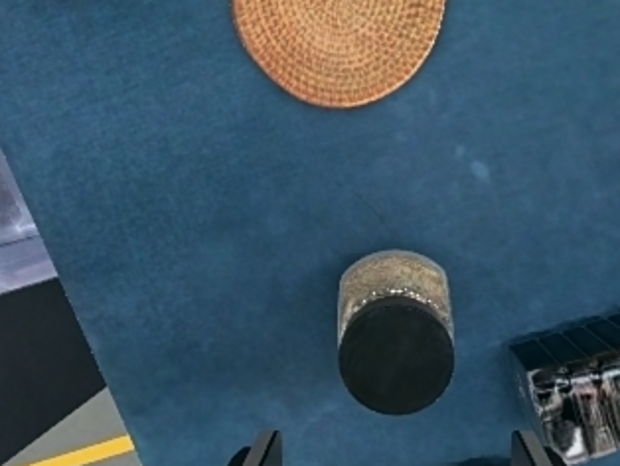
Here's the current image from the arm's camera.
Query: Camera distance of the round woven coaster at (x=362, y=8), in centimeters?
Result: Around 26.9 cm
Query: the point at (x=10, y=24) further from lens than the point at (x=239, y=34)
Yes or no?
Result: Yes
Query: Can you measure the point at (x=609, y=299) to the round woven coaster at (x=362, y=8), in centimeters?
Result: Around 29.5 cm
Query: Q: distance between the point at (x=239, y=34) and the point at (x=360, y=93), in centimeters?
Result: Around 9.8 cm
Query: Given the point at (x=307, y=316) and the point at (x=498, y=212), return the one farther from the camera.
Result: The point at (x=307, y=316)
